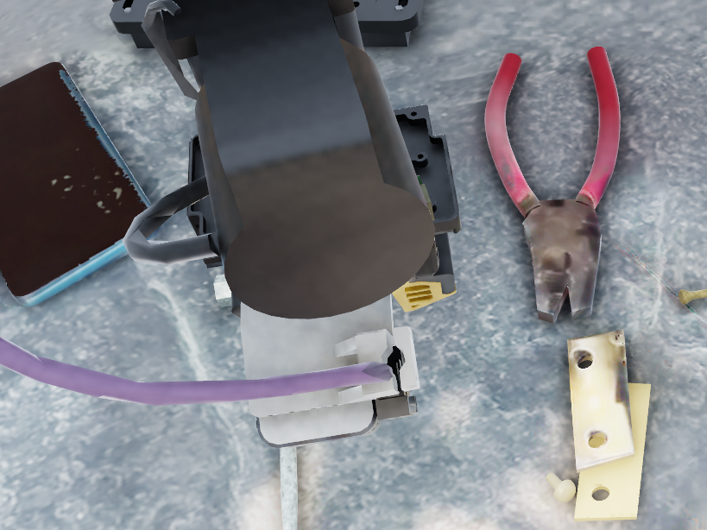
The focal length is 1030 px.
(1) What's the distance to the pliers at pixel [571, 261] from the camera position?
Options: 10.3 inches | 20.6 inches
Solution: 20.6 inches
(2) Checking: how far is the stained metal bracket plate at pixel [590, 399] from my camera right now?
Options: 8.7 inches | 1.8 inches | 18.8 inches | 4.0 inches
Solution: 18.8 inches
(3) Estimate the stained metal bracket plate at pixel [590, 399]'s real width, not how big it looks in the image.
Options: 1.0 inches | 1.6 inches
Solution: 1.0 inches
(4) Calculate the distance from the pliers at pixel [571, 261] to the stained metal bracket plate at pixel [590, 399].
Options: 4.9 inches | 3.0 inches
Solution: 3.0 inches
